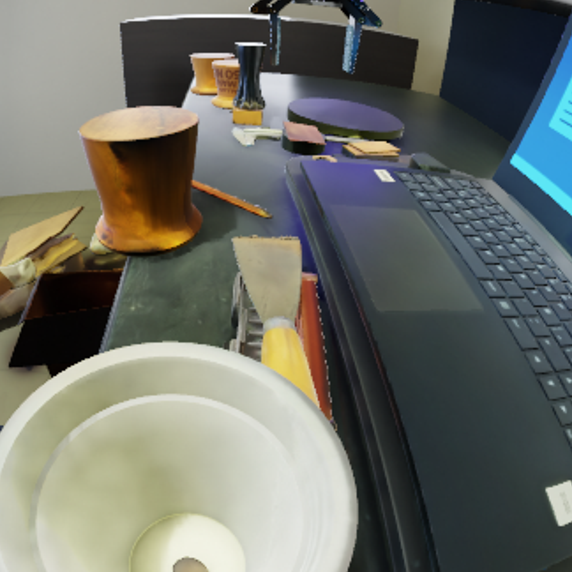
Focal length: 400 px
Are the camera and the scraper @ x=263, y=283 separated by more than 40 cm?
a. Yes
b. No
b. No
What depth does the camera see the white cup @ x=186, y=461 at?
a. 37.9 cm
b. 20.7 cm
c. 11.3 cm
c. 11.3 cm
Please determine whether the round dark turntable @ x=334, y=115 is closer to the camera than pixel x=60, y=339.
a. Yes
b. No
a. Yes
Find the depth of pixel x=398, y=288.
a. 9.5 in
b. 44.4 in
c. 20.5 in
a. 9.5 in
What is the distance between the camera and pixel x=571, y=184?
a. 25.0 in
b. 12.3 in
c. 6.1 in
b. 12.3 in
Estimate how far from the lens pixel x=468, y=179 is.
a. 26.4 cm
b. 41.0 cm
b. 41.0 cm
